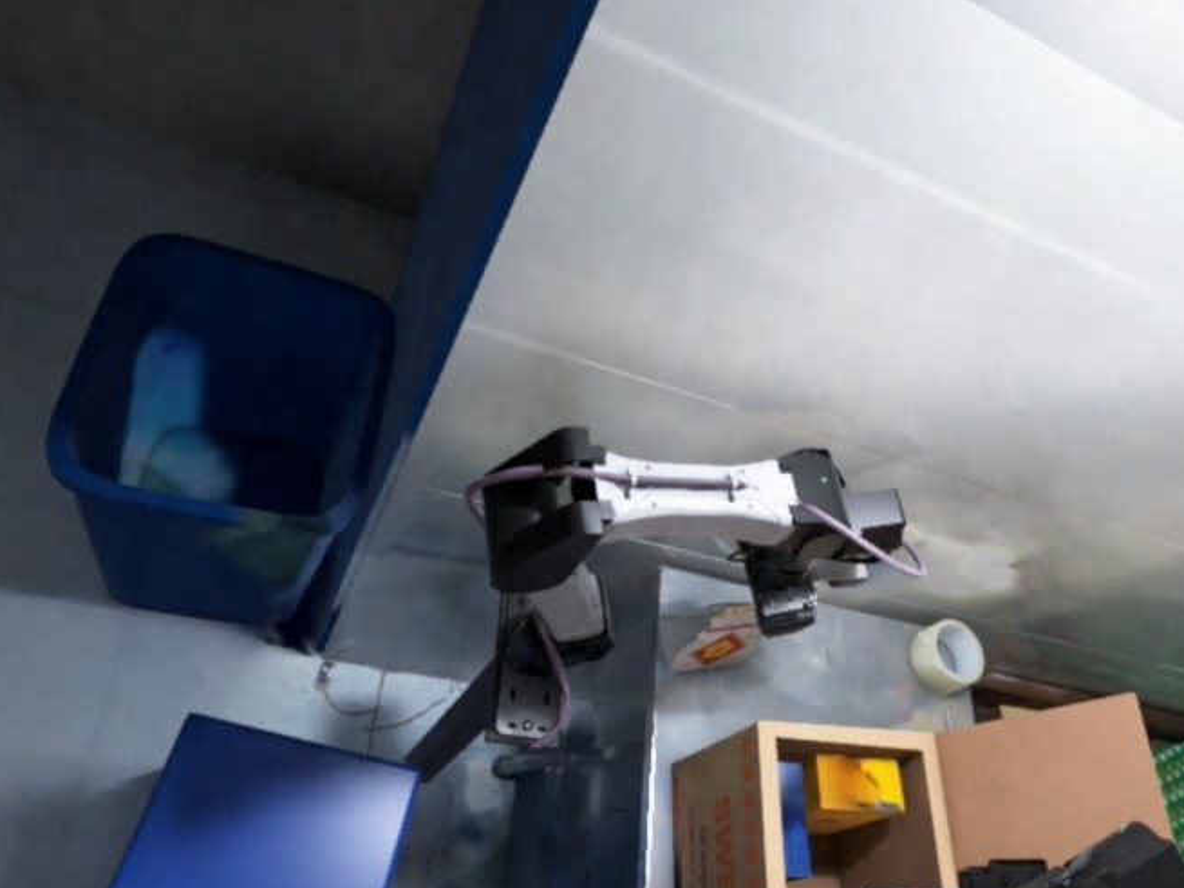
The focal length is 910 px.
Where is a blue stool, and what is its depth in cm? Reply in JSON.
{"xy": [275, 821], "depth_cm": 100.5}
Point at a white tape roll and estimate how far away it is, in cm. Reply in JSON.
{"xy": [930, 659], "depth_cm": 129.8}
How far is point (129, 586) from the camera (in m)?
1.378
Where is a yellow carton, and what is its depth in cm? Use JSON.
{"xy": [861, 794], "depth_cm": 98.6}
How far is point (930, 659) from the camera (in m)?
1.298
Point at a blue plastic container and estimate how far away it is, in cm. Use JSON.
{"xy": [243, 454], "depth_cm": 165.0}
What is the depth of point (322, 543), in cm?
128.0
